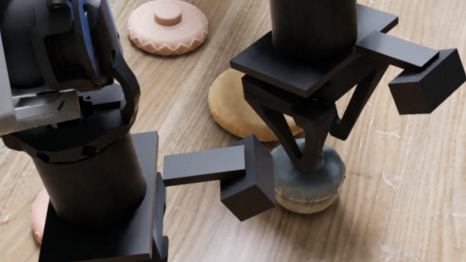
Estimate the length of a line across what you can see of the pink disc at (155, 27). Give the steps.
Actual size ≈ 7.6 cm
Opposite edges: (126, 27), (207, 27)
Size in the image = 207 - 126 = 81 px
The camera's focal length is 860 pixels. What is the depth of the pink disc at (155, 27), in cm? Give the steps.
Distance = focal length · actual size / size in the image = 860 · 7.6 / 81 = 80.7 cm
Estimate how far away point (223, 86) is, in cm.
74.6
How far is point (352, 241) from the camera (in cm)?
65.5
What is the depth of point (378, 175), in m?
0.70
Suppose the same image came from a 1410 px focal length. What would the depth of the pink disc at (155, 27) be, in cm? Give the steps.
Distance = focal length · actual size / size in the image = 1410 · 7.6 / 81 = 132.3 cm
